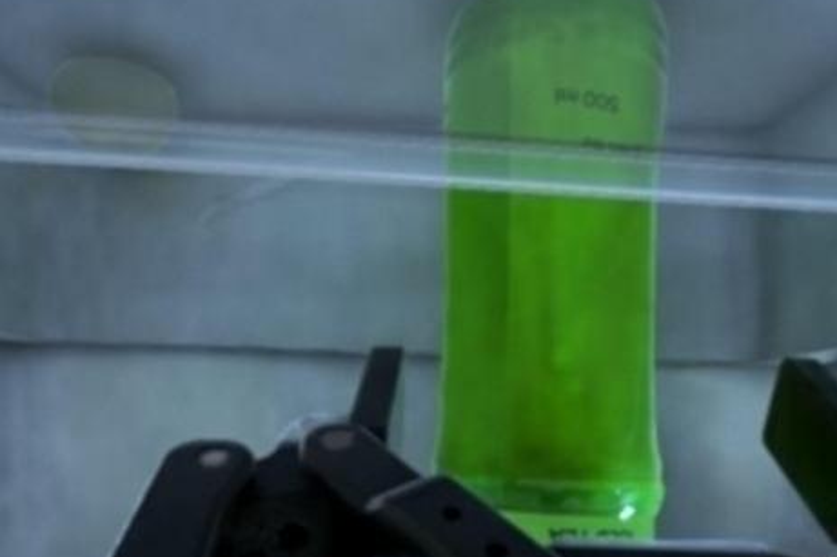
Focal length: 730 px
Query: What is the remaining forward travel for the fingers to reach the spot at (11,233)?
Options: 7 cm | 5 cm | 11 cm | 3 cm
Result: 11 cm
Query: Is the gripper pointing at the spot at (482,240) tightly enough, meaning within 5 cm?
Options: No | Yes
Result: Yes
Query: To center the spot at (11,233) on the gripper's axis, what sideways and vertical motion is required?
Options: 20 cm to the left, 0 cm up | 20 cm to the right, 0 cm up
Result: 20 cm to the left, 0 cm up
